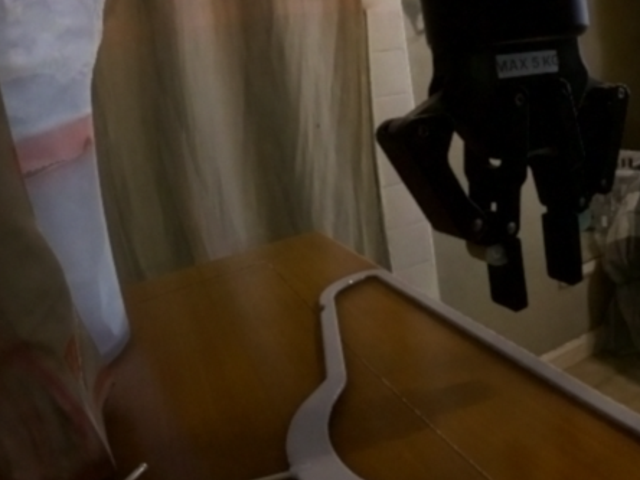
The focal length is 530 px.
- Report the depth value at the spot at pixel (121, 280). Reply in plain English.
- It's about 105.5 cm away.
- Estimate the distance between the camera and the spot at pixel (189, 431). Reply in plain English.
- It's roughly 28.8 cm from the lens.
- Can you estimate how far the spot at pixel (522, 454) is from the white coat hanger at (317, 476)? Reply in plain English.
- My estimate is 9.2 cm.
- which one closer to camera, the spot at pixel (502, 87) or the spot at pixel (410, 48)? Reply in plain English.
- The nearer one is the spot at pixel (502, 87).
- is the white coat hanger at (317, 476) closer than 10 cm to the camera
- No
